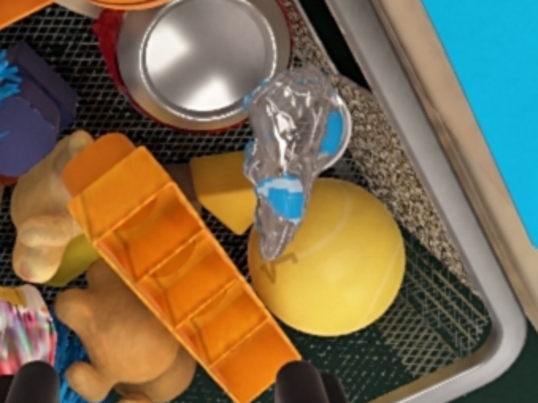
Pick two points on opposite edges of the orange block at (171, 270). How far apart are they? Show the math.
True size: about 3.0 cm
Endpoints: (139, 297), (213, 238)
Apparent size = sqrt((213 - 139)^2 + (297 - 238)^2) = 95 px
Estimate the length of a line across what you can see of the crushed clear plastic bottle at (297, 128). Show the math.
True size: about 4.9 cm
Endpoints: (296, 68), (300, 225)
Apparent size = sqrt((300 - 296)^2 + (225 - 68)^2) = 157 px
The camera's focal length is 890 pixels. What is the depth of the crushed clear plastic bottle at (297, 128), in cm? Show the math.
Depth = focal length * true size / apparent size = 890 * 4.9 / 157 = 27.8 cm
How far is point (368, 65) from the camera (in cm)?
25.9
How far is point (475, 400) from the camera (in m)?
0.41
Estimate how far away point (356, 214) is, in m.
0.32
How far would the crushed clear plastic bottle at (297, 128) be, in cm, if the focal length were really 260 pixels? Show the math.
Depth = focal length * true size / apparent size = 260 * 4.9 / 157 = 8.1 cm
